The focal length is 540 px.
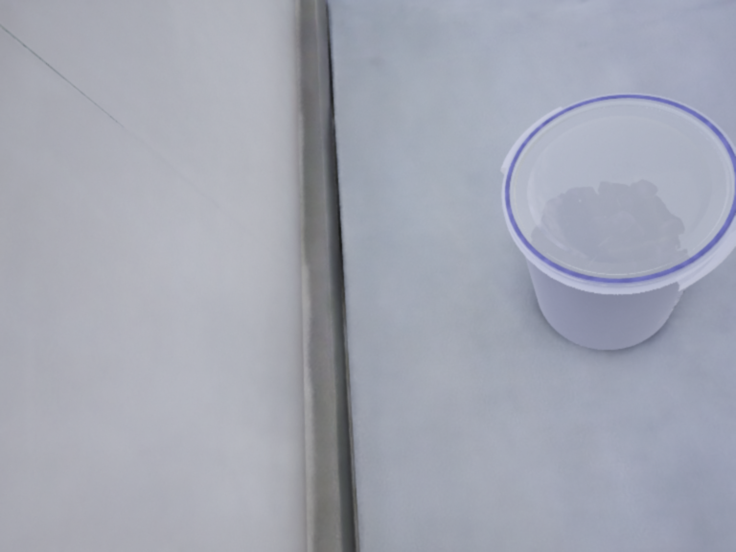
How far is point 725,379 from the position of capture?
12.79 inches

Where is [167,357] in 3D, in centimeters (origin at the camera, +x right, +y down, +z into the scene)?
(-9.5, 3.9, 25.7)

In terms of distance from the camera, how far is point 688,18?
42.1cm

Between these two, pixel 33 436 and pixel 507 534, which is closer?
pixel 33 436

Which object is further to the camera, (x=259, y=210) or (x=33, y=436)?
(x=259, y=210)

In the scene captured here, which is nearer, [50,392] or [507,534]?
[50,392]

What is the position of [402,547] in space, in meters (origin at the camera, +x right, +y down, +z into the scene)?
(0.023, 0.177, 0.352)

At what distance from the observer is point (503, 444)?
354mm

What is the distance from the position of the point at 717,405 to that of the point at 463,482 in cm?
15.9

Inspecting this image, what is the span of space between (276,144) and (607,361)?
291mm

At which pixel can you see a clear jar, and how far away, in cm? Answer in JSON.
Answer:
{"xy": [567, 312], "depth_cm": 30.1}

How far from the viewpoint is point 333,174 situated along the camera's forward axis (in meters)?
0.481

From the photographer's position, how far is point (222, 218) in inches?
13.03

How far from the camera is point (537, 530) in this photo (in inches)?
12.99

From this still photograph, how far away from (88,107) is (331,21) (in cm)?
37.9

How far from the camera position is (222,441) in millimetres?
286

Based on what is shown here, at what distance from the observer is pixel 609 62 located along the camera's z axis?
1.411ft

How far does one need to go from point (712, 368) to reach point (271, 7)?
17.57 inches
